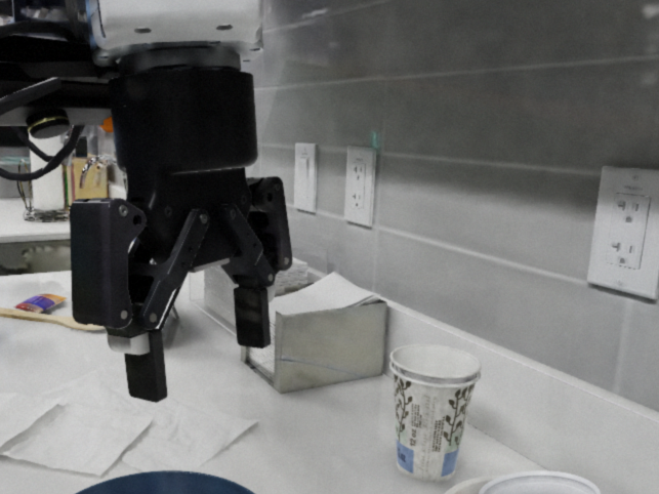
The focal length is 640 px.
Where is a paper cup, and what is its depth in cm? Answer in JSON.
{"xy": [436, 441], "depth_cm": 62.9}
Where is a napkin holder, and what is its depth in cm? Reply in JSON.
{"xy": [342, 352], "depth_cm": 87.6}
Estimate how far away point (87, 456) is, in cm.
66.9
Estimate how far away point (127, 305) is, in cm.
29.5
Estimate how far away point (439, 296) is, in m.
0.835
